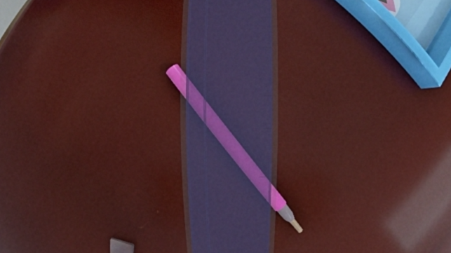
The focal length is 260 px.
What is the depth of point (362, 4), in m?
0.109
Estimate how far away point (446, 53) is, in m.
0.108
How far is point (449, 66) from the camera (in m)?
0.108
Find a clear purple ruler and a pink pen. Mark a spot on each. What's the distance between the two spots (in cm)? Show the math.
Clear purple ruler: pixel (215, 115), depth ~ 8.4 cm
Pink pen: pixel (287, 216), depth ~ 12.8 cm
Difference in the image plane ~ 5.8 cm
Depth difference = 12.8 - 8.4 = 4.4 cm
Straight-line distance = sqrt(difference in the image plane**2 + depth difference**2) = sqrt(5.8**2 + 4.4**2) = 7.3 cm
